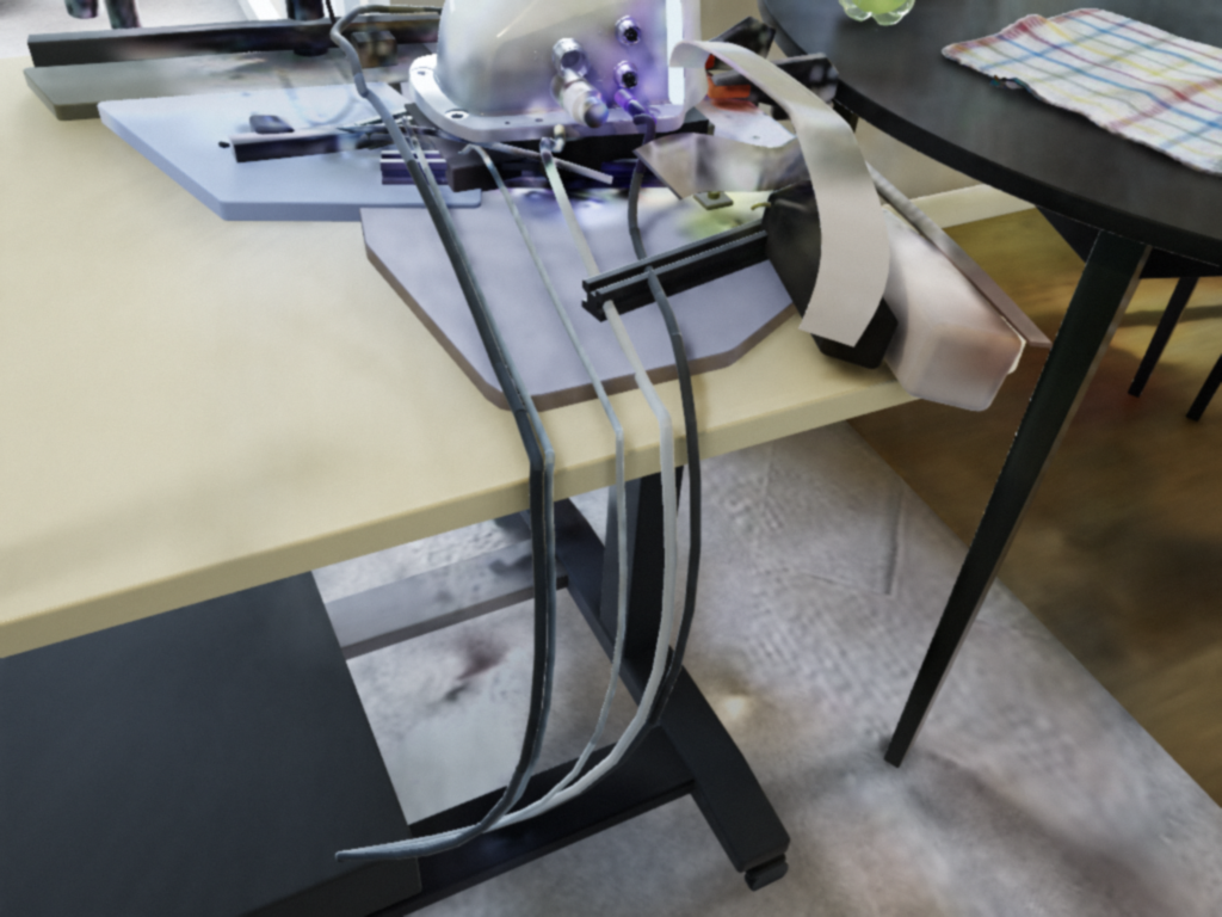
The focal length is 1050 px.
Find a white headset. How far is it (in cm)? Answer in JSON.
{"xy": [838, 269], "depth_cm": 56.0}
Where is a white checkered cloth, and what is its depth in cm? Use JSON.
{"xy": [1148, 90], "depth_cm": 89.1}
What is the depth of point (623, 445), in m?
0.537
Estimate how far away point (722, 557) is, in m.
1.509
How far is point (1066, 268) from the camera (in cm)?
217.0
